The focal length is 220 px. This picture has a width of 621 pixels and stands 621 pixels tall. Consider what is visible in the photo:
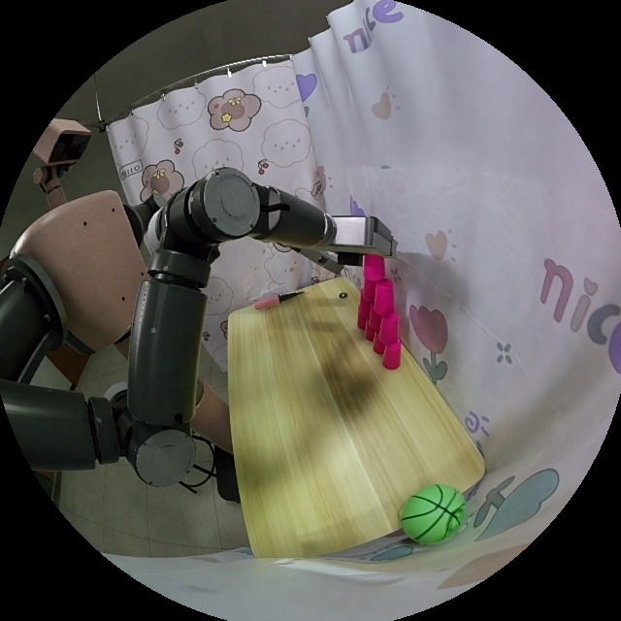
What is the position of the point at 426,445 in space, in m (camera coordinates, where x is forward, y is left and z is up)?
(0.421, -0.285, -0.332)

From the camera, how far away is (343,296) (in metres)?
0.94

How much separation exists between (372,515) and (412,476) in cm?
13.0

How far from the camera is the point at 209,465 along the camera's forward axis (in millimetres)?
1076

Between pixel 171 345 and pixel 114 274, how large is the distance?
0.988 feet

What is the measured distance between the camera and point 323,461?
1.485 feet

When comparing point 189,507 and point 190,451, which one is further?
point 189,507

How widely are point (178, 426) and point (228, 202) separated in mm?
198

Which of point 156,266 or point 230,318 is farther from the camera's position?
point 230,318

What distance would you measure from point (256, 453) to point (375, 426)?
319mm

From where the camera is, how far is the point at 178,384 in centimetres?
14.3

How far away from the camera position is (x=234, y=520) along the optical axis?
0.79 m

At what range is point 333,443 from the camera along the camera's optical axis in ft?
1.59

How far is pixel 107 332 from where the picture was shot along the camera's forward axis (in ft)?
0.87

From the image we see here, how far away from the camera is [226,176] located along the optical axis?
0.444 ft

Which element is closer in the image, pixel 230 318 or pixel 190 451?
pixel 190 451

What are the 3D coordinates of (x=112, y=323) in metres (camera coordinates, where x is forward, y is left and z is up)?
(0.271, 0.340, -0.022)
